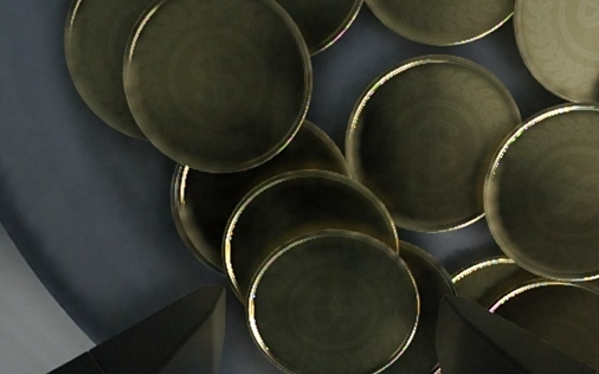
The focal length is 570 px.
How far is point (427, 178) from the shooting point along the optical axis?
0.354 feet

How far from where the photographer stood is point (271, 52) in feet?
0.332

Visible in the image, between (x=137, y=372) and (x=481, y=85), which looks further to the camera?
(x=481, y=85)

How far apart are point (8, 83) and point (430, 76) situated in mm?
74

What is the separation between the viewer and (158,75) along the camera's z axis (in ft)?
0.338

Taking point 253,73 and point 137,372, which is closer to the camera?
point 137,372

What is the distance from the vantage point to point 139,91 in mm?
104

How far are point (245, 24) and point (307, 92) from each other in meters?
0.016

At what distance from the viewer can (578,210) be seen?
104mm

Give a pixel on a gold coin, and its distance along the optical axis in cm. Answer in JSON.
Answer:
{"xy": [308, 322], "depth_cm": 11.0}

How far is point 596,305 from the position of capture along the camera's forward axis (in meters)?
0.107

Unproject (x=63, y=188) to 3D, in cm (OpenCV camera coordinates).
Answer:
(-4.3, 0.0, 10.6)

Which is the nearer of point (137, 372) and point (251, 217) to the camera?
point (137, 372)

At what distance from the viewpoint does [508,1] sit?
0.331 feet

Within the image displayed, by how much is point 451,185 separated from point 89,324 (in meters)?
0.072

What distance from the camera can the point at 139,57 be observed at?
0.337 feet

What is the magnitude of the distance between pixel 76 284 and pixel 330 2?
0.221ft

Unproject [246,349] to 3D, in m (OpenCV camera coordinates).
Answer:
(-0.011, 0.033, 0.115)
